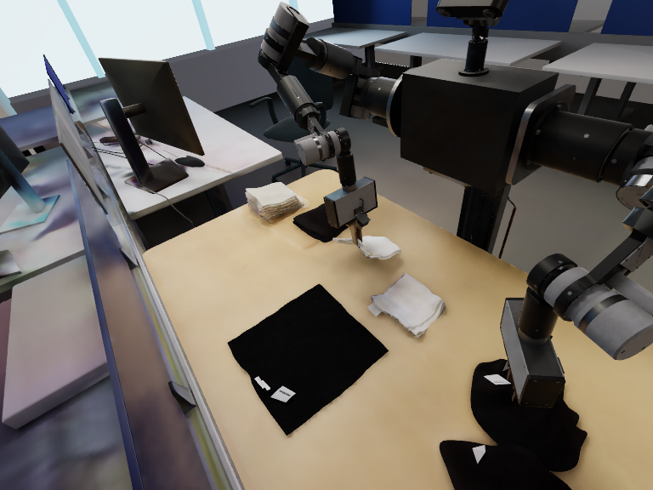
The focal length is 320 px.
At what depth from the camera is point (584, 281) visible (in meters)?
0.354

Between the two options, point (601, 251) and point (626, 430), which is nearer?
point (626, 430)

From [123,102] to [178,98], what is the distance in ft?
1.722

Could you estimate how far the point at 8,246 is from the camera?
1.404 meters

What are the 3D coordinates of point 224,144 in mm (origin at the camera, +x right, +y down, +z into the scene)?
(-571, -567, 1824)

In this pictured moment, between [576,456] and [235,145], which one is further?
[235,145]

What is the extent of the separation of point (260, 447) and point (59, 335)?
2.038 feet

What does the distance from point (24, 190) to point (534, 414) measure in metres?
2.077

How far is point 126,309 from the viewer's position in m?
0.668

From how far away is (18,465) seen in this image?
26.48 inches

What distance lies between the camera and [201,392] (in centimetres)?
78.0

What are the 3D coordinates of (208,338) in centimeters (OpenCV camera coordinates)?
(-33.0, 26.1, 90.8)

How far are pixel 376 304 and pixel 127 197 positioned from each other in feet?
4.133

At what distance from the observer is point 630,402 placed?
2.168 feet

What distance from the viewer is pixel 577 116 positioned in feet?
2.230

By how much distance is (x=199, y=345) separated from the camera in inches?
35.14

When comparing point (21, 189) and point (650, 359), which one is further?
point (21, 189)
